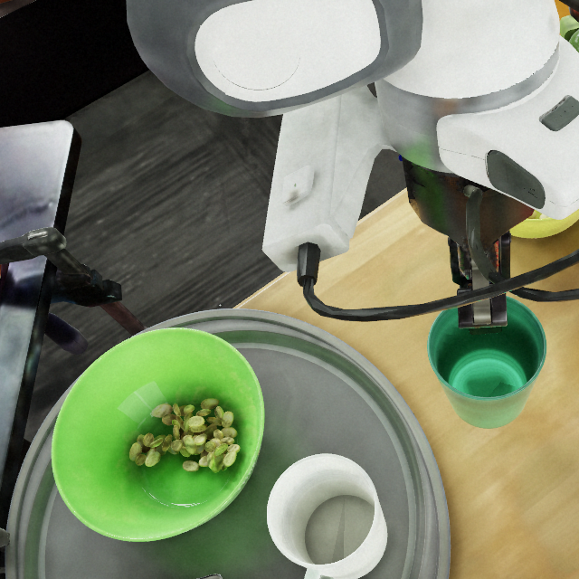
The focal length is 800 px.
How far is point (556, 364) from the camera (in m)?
0.623
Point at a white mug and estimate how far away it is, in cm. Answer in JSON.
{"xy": [332, 515], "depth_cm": 58.6}
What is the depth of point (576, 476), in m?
0.579
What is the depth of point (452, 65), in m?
0.333
